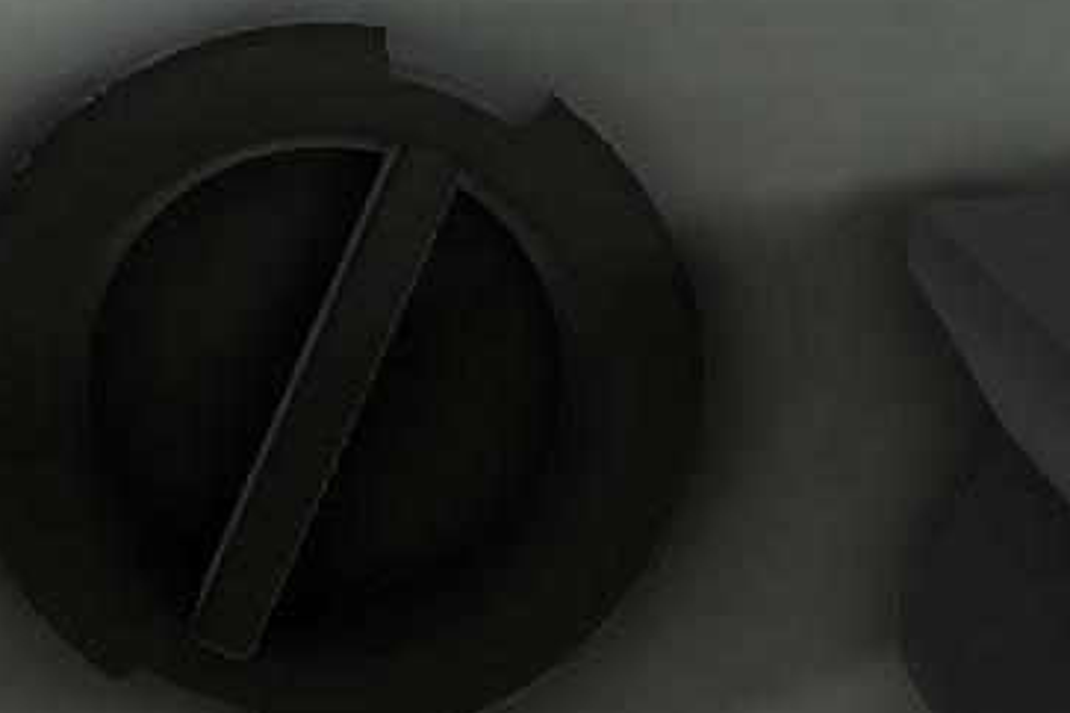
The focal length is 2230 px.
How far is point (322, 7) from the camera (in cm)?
10.3
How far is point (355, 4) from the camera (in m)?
0.103
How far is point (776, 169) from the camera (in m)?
0.104
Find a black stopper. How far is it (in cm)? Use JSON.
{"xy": [328, 413], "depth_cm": 10.0}
